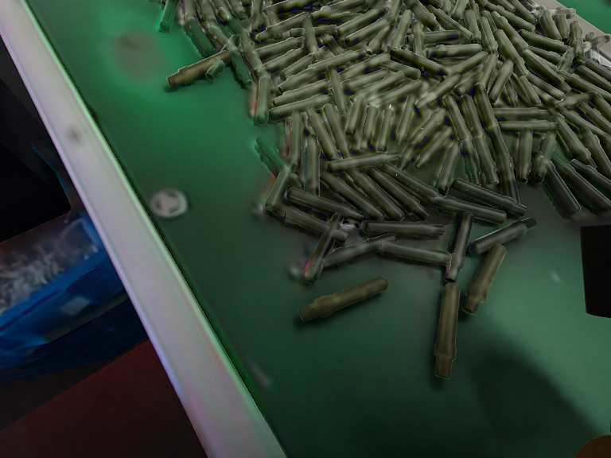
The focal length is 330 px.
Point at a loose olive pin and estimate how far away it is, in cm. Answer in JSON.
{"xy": [369, 289], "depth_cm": 11.8}
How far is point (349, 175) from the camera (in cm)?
14.3
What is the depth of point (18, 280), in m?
0.590
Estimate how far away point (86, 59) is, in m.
0.165
